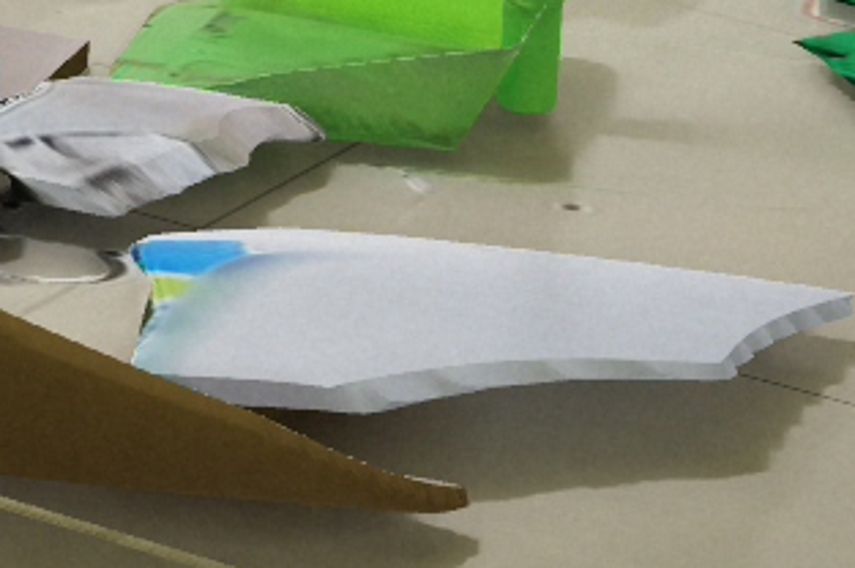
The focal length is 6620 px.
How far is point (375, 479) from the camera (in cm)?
367.0
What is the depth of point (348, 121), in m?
4.334
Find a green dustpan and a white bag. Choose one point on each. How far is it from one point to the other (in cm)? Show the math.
Green dustpan: at (318, 17), depth ~ 458.3 cm
White bag: at (400, 329), depth ~ 385.6 cm
Difference across the image ~ 16.5 cm
Depth difference = 458.3 - 385.6 = 72.7 cm
Straight-line distance = sqrt(difference across the image**2 + depth difference**2) = sqrt(16.5**2 + 72.7**2) = 74.5 cm
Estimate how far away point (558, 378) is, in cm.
382.8
